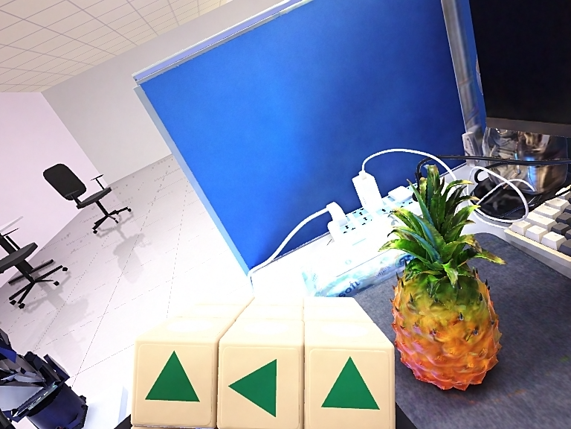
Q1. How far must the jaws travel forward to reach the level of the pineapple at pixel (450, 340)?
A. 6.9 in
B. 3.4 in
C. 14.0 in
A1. A.

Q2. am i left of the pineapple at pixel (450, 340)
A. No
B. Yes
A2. B.

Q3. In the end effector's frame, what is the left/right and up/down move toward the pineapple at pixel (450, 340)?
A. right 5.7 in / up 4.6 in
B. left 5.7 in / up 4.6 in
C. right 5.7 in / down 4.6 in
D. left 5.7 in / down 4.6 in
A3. C.

